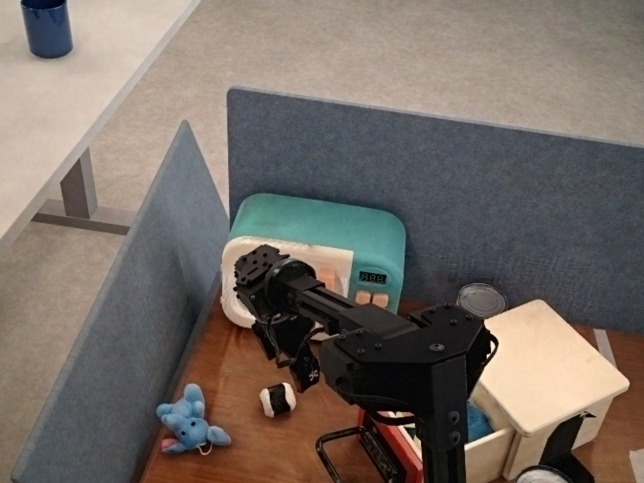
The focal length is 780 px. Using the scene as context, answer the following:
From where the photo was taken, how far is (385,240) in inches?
36.62

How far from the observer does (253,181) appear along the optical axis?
39.23 inches

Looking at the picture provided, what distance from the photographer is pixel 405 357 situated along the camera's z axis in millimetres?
458

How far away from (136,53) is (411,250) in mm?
747

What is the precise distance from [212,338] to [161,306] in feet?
0.251

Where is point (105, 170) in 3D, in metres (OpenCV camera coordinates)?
(-0.676, -0.221, 2.429)

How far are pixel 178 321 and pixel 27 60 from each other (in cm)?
69.6

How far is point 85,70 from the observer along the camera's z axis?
1408mm

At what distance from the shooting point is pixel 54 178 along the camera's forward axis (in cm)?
115.9

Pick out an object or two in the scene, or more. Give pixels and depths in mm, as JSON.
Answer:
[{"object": "blue elephant", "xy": [184, 426], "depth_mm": 847}, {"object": "blue mug", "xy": [58, 43], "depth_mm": 1419}]

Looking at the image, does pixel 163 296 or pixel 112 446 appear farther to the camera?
pixel 163 296

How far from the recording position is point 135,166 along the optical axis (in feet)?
8.060

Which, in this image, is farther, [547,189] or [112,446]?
[547,189]

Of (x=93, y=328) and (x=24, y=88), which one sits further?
(x=24, y=88)

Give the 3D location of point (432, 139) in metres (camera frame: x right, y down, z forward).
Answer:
(0.130, -0.120, 0.915)

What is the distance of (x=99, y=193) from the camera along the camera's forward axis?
2.332 m

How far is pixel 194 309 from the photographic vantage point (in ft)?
3.512

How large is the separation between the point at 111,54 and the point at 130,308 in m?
0.733
